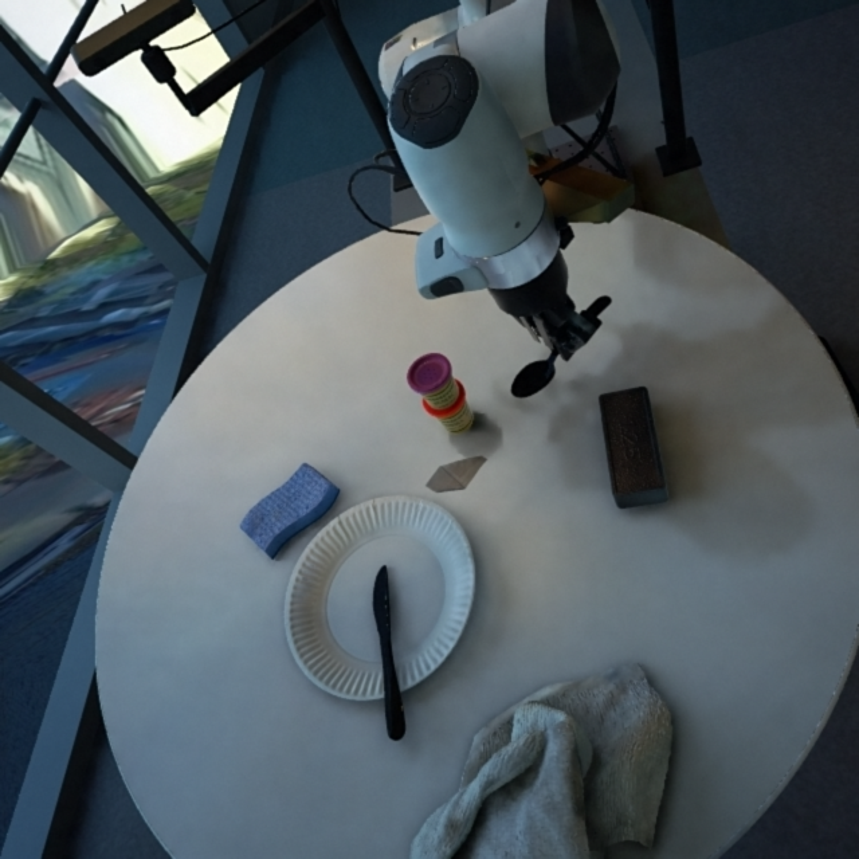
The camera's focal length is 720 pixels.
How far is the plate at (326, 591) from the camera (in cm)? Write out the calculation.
Real size ≈ 22.5 cm
Edge pixels: (304, 673), (457, 520)
Apparent size = √((457 − 304)² + (673 − 520)²) = 216 px
Depth = focal length × real size ÷ apparent size = 720 × 22.5 ÷ 216 = 75.0 cm
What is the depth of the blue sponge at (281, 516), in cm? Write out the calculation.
Real size ≈ 11.4 cm
Edge pixels: (253, 541), (326, 477)
Apparent size = √((326 − 253)² + (541 − 477)²) = 97 px
Depth = focal length × real size ÷ apparent size = 720 × 11.4 ÷ 97 = 84.6 cm
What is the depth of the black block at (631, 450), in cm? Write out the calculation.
Real size ≈ 12.7 cm
Edge pixels: (620, 390), (642, 505)
Apparent size = √((642 − 620)² + (505 − 390)²) = 117 px
Depth = focal length × real size ÷ apparent size = 720 × 12.7 ÷ 117 = 78.2 cm
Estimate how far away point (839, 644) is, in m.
0.60
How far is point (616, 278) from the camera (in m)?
0.88
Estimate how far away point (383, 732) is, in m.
0.70
